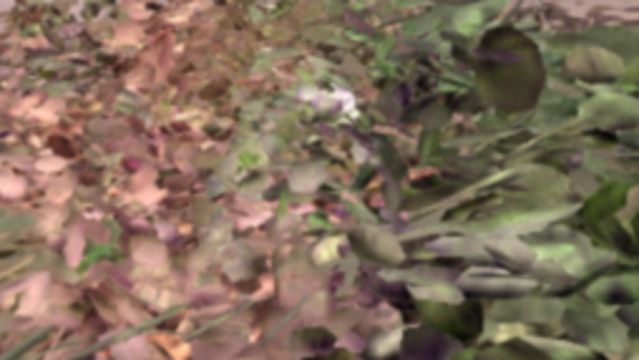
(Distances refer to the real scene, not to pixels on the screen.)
Let me check the distance from the point at (147,346) to the point at (330,112).
7.4cm
For this image, determine the depth of the point at (147,346).
12.7cm
Determine whether the point at (330,99) or the point at (129,28) is closer to the camera.
The point at (330,99)
How far off is the point at (514,44) from whoever took this picture?
7.3cm
